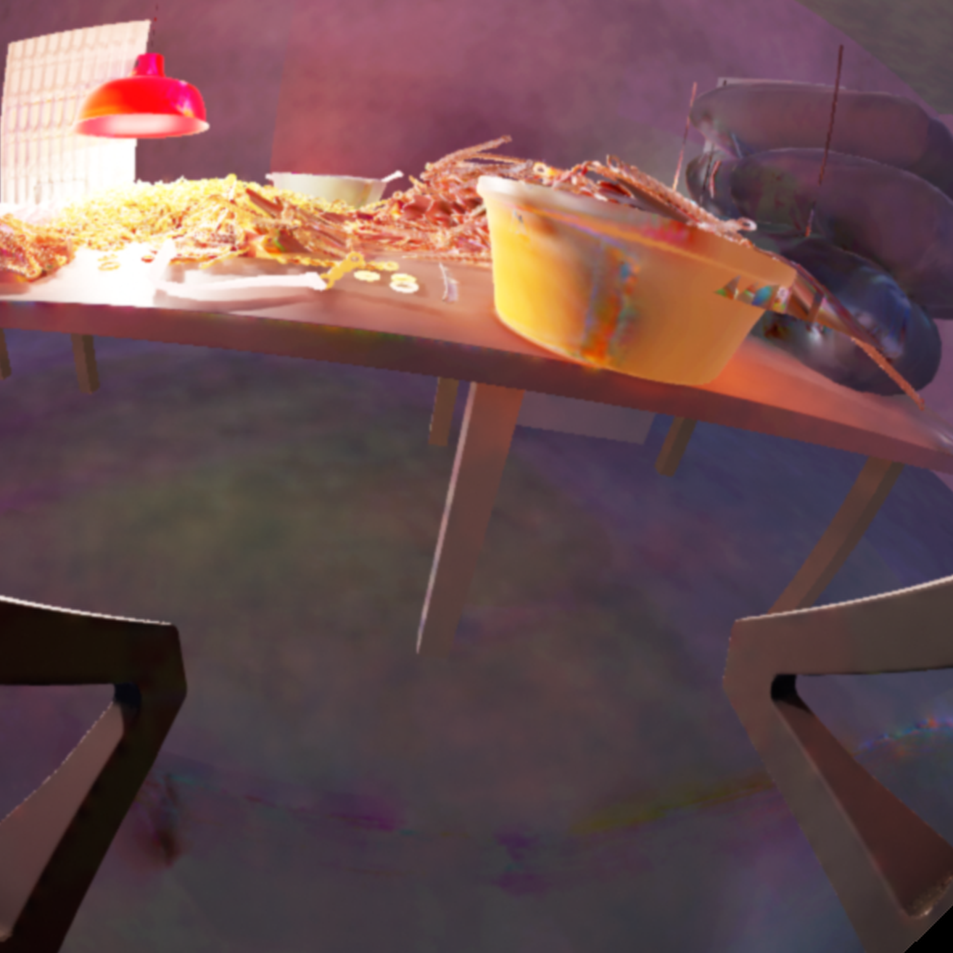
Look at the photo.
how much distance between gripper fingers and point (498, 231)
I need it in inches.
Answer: Around 14.6 inches
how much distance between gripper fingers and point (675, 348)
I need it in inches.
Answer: Around 12.9 inches
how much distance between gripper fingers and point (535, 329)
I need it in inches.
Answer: Around 13.3 inches
